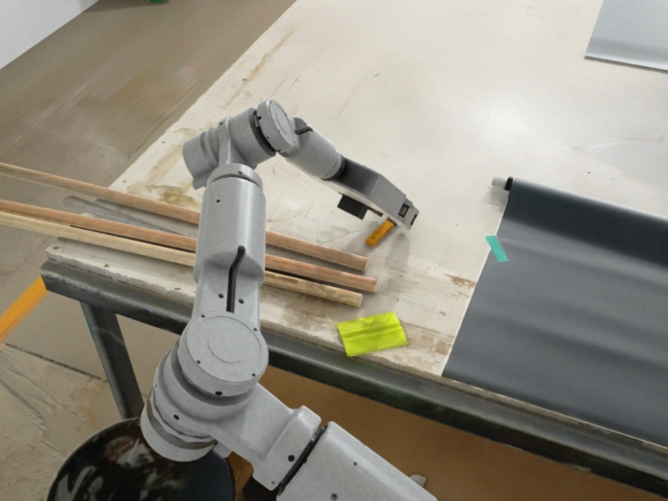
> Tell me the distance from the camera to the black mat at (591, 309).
3.8 ft
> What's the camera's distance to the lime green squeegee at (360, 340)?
3.7 ft
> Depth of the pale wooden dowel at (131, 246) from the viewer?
4.1 ft
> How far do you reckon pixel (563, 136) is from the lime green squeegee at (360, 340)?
2.2 ft
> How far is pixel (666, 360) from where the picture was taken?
3.6 ft
